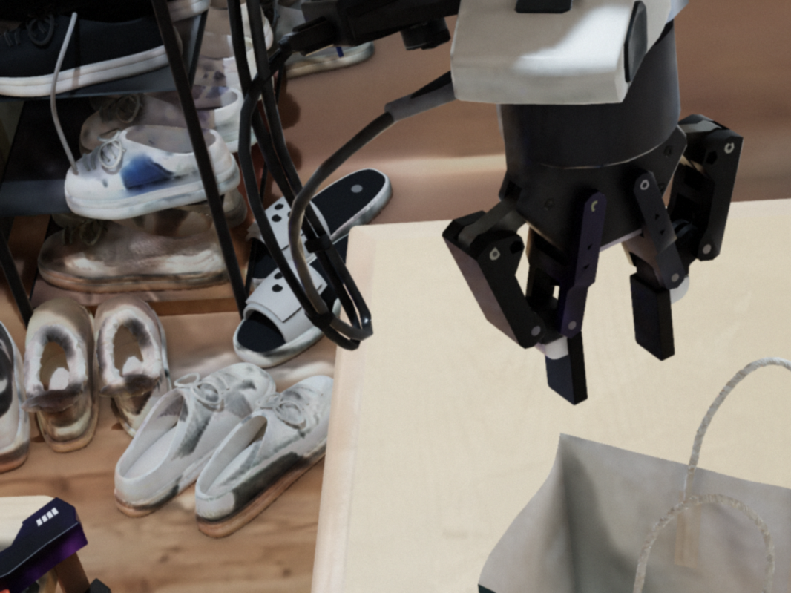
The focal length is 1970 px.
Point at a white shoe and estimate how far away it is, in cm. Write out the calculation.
Pixel: (283, 458)
Opposite edges: (238, 423), (291, 482)
Size in the image = sqrt((291 - 238)**2 + (482 - 423)**2) = 79 px
True size ~ 9.9 cm
Distance = focal length * true size / size in the image = 1970 * 9.9 / 79 = 246.9 cm
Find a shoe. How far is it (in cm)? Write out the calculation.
Pixel: (146, 167)
Opposite edges: (119, 127), (140, 215)
Size in the image = sqrt((140 - 119)**2 + (215 - 127)**2) = 90 px
True size ~ 11.2 cm
Distance = focal length * true size / size in the image = 1970 * 11.2 / 90 = 245.2 cm
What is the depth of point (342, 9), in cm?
80.0
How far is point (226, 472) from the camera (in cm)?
239.3
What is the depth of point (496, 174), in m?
2.77
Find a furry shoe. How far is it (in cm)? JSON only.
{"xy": [67, 407], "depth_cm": 244.8}
